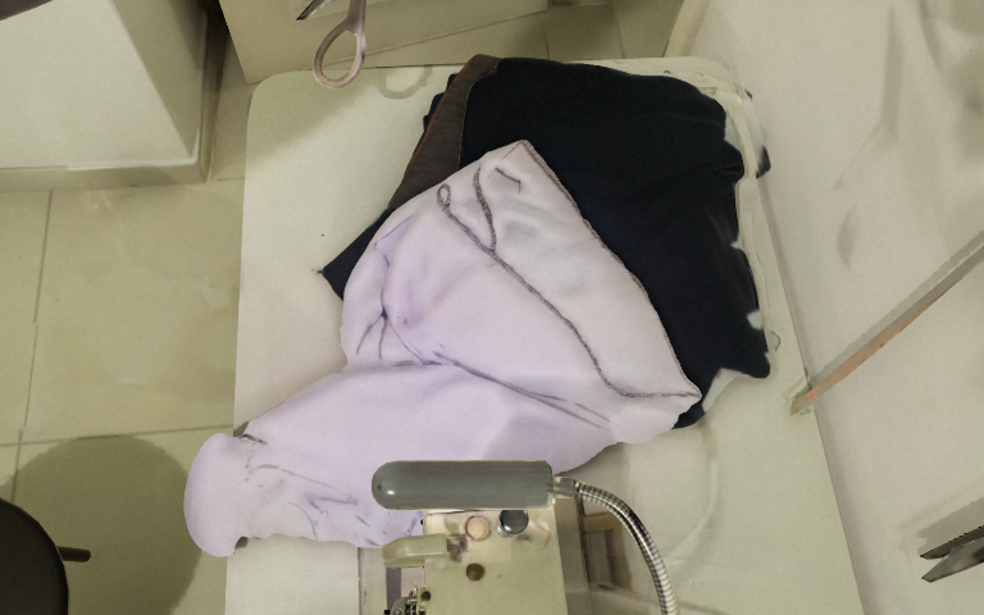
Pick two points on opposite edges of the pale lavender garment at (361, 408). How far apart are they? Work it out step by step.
Real size ≈ 40.0 cm
Edges: (183, 505), (623, 266)
Size in the image = sqrt((623 - 183)^2 + (505 - 266)^2) = 501 px
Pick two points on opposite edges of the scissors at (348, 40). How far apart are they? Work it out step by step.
Real size ≈ 7.3 cm
Edges: (325, 86), (366, 5)
Size in the image = sqrt((366 - 325)^2 + (86 - 5)^2) = 91 px
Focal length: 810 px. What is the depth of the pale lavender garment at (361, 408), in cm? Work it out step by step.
Distance = focal length * real size / size in the image = 810 * 40.0 / 501 = 64.7 cm
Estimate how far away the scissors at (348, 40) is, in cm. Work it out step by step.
Distance = focal length * real size / size in the image = 810 * 7.3 / 91 = 65.0 cm
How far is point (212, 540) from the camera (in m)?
0.629
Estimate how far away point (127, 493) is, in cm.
142.4
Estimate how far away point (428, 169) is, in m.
0.754
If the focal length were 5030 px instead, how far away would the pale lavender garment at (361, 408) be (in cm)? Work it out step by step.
Distance = focal length * real size / size in the image = 5030 * 40.0 / 501 = 401.6 cm
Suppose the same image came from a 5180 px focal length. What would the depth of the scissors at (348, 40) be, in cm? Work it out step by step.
Distance = focal length * real size / size in the image = 5180 * 7.3 / 91 = 415.5 cm
